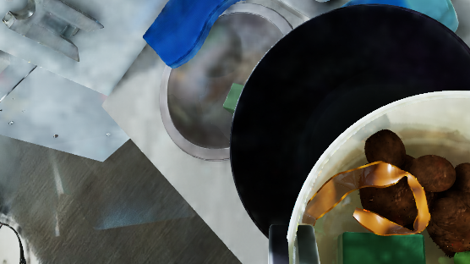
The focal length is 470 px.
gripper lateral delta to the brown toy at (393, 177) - right by 4 centimetres
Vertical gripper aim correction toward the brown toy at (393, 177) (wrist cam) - up
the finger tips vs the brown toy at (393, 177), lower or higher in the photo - lower
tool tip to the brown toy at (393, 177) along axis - 2 centimetres
